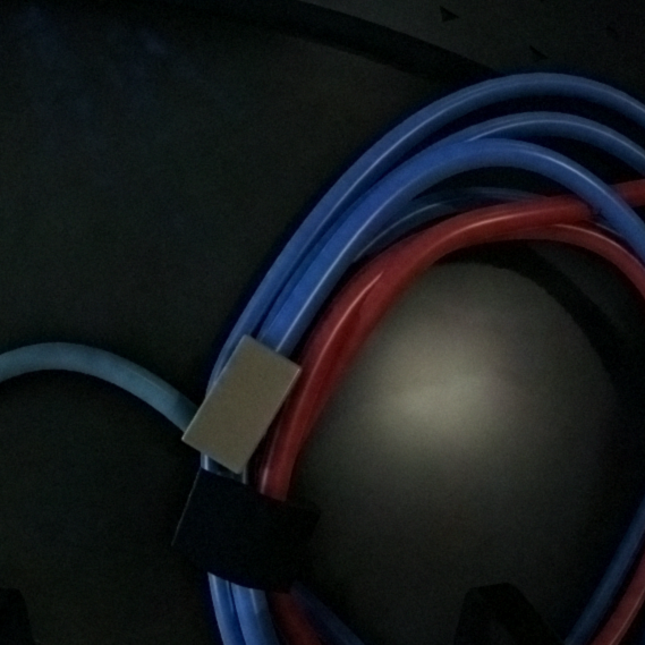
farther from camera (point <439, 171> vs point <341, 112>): Point <341, 112>
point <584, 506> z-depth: 123 millimeters
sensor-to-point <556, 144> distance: 137 millimeters
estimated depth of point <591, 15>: 134 millimeters
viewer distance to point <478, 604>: 62 millimeters
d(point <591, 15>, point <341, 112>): 87 millimeters
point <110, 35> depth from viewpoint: 121 millimeters
